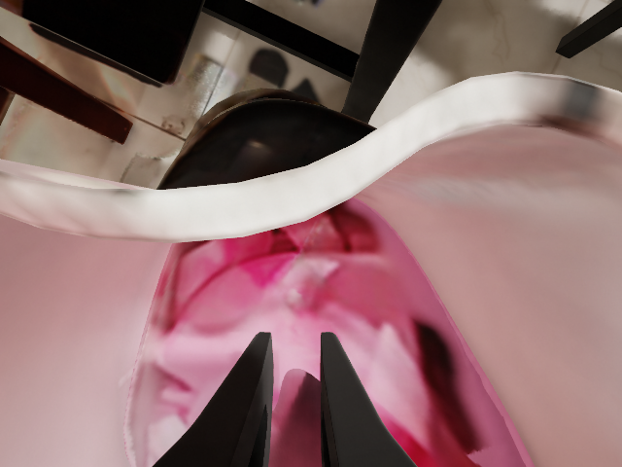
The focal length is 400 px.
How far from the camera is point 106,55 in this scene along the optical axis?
66.5cm

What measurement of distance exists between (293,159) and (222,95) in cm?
53.8

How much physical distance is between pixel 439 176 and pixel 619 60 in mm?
917

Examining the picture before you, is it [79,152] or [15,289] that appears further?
[79,152]

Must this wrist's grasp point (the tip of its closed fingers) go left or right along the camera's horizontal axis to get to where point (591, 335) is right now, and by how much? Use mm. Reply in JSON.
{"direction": "right", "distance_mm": 56}

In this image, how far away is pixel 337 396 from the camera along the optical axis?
6.5 centimetres

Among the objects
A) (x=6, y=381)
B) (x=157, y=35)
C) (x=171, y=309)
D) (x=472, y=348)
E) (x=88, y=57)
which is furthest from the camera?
(x=88, y=57)

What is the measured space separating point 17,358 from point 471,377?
0.133 m

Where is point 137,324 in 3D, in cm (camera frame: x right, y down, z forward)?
(-8.2, 4.3, 19.0)

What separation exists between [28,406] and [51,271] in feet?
0.151

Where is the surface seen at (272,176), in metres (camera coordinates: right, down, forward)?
(-0.004, -0.005, 0.039)

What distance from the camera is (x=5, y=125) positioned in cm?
74.2

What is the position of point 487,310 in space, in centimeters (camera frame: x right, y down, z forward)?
(5.1, 2.2, 11.5)

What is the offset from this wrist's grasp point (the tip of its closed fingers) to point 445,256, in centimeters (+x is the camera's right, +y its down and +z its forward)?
(4.6, -2.0, 3.3)

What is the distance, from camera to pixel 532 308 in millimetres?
92

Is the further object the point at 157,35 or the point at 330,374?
the point at 157,35

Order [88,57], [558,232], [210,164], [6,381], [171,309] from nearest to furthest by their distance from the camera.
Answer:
[558,232]
[6,381]
[171,309]
[210,164]
[88,57]

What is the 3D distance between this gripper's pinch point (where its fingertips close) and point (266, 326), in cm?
9.7

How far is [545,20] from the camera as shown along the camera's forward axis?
744 millimetres

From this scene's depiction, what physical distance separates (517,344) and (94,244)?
0.115 metres

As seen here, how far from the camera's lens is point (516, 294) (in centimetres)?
9.5

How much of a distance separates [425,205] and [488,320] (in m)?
0.039

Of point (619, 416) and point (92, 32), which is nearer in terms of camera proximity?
point (619, 416)

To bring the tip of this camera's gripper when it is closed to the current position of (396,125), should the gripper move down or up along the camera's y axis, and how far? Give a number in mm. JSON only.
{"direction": "up", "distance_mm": 38}

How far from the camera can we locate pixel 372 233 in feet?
0.563

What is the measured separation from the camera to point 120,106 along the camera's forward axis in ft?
2.437

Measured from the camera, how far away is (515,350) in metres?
0.107
